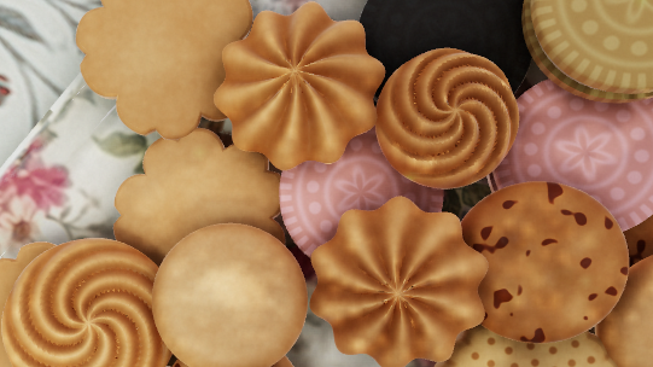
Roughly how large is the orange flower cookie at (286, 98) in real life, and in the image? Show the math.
Real size ≈ 4.7 cm
Edge pixels: (237, 148), (361, 24)
Size in pixels = √((361 − 237)² + (148 − 24)²) = 175 px
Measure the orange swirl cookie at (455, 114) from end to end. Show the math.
Real size ≈ 3.6 cm
Edge pixels: (382, 151), (510, 87)
Size in pixels = √((510 − 382)² + (151 − 87)²) = 143 px
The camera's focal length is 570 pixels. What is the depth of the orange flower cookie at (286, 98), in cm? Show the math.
Depth = focal length × real size ÷ size in pixels = 570 × 4.7 ÷ 175 = 15.3 cm
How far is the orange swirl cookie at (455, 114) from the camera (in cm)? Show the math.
Depth = focal length × real size ÷ size in pixels = 570 × 3.6 ÷ 143 = 14.3 cm
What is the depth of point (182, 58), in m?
0.166
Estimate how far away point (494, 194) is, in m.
0.152
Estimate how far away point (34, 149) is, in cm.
17.4
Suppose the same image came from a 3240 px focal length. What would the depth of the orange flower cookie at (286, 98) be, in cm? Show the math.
Depth = focal length × real size ÷ size in pixels = 3240 × 4.7 ÷ 175 = 87.0 cm
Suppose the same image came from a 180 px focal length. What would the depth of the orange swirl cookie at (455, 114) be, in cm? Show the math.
Depth = focal length × real size ÷ size in pixels = 180 × 3.6 ÷ 143 = 4.5 cm
